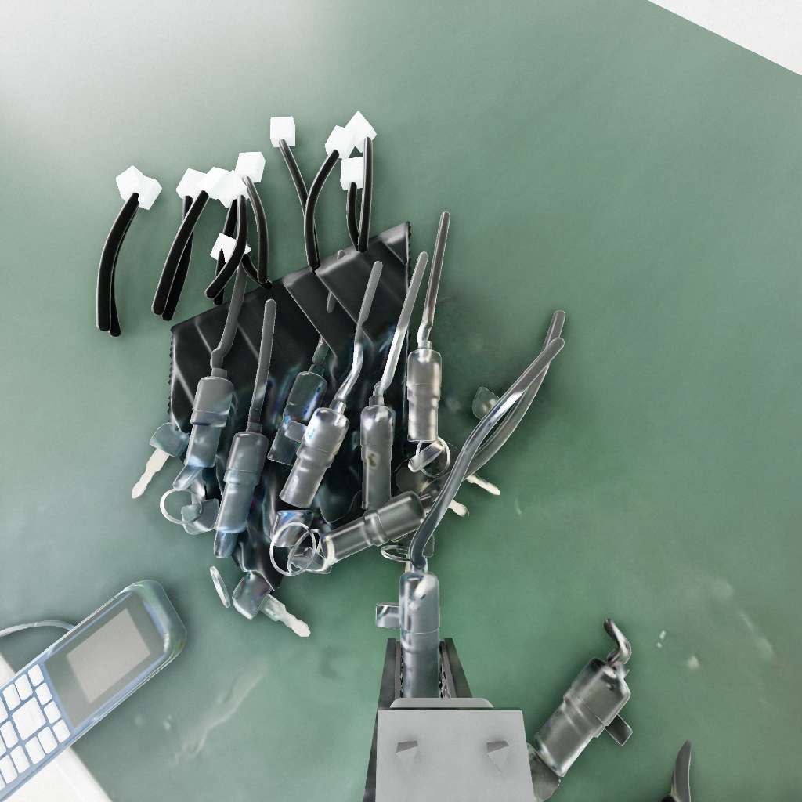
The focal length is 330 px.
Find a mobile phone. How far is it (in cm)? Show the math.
Location: (67, 681)
Edges: (44, 650), (102, 718)
Apparent span = √((102 − 44)² + (718 − 650)²) = 89 px
Actual span ≈ 5.0 cm
Distance from the camera = focal length × actual span ÷ apparent span = 330 × 5.0 ÷ 89 = 18.5 cm
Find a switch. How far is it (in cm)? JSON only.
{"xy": [401, 514], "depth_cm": 17.2}
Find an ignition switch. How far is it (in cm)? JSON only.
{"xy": [404, 616], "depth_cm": 15.2}
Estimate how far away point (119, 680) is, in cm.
17.9
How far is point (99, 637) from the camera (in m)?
0.18
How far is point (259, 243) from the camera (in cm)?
24.4
